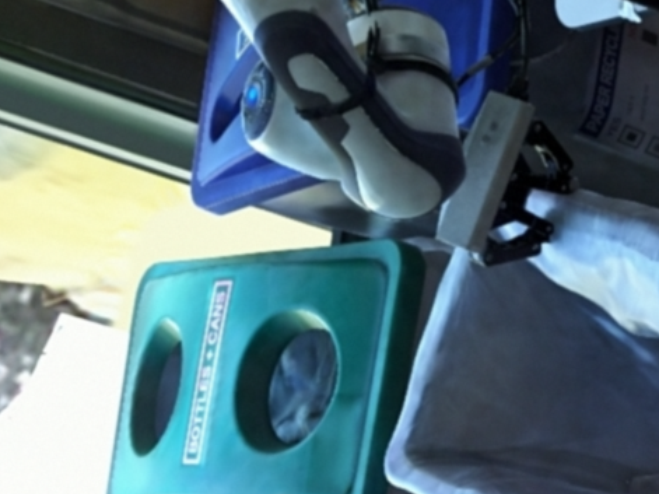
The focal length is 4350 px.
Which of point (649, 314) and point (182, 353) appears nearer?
point (649, 314)

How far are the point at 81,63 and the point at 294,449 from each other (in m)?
0.609

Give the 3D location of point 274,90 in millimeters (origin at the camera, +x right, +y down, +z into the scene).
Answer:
(-45, -128, 3549)

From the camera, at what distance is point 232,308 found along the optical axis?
427.0cm

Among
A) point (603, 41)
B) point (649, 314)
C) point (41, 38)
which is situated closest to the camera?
point (649, 314)

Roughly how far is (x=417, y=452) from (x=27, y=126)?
1.016m

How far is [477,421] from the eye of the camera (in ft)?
12.531

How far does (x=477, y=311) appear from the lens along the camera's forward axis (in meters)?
3.820

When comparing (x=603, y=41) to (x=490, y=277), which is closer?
(x=490, y=277)

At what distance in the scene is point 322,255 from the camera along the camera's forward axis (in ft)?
13.894

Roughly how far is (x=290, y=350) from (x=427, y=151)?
1.004m

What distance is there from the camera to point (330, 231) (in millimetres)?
4925

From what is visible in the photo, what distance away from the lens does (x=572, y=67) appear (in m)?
4.221

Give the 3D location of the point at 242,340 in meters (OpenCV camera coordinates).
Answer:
(-0.084, 0.091, 4.241)

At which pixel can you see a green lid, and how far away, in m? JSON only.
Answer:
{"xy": [193, 475], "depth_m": 4.254}

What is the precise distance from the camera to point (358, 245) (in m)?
4.181

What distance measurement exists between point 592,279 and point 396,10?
0.325 m

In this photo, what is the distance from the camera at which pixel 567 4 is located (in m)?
4.059
